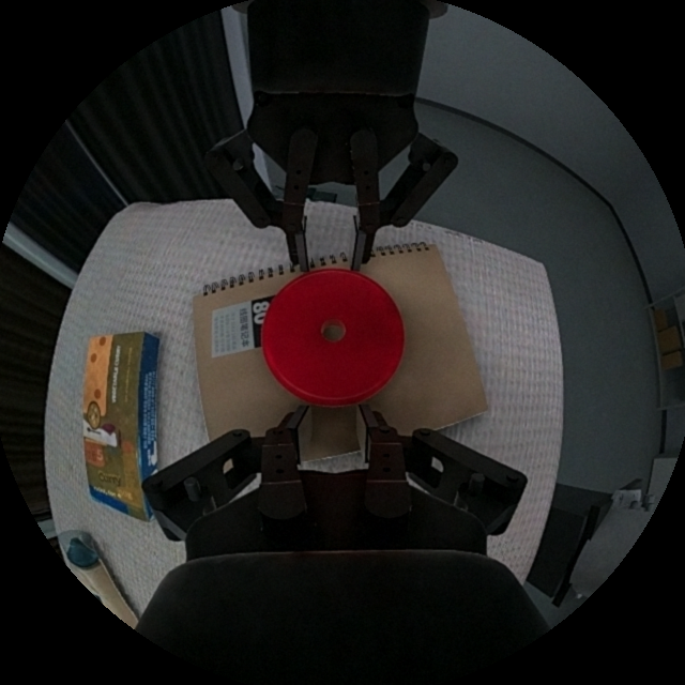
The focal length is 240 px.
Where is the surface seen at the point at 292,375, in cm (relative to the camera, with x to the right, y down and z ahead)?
(-3.1, 2.0, 14.7)

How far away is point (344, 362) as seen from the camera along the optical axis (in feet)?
0.50

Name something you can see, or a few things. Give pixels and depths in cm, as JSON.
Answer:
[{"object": "red round disc", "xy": [308, 306], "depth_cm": 15.9}]

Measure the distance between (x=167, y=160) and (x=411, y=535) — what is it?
57.1cm

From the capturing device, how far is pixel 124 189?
0.837ft

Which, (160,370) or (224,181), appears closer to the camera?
(224,181)

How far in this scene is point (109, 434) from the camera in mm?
126

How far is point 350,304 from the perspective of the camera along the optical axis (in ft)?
0.53

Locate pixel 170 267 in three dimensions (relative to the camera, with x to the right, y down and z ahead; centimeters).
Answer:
(-17.1, -7.5, 19.4)

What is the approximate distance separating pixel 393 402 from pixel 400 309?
0.225 feet

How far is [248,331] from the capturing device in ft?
0.55

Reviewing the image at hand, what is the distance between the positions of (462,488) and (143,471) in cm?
21.1

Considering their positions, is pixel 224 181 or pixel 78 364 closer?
pixel 224 181

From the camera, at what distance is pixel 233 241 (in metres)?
0.20

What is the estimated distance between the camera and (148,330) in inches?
6.97

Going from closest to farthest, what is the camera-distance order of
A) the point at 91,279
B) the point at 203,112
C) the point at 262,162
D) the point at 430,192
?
the point at 430,192
the point at 91,279
the point at 203,112
the point at 262,162

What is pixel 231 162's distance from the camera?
92mm

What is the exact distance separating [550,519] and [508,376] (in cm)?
28.0
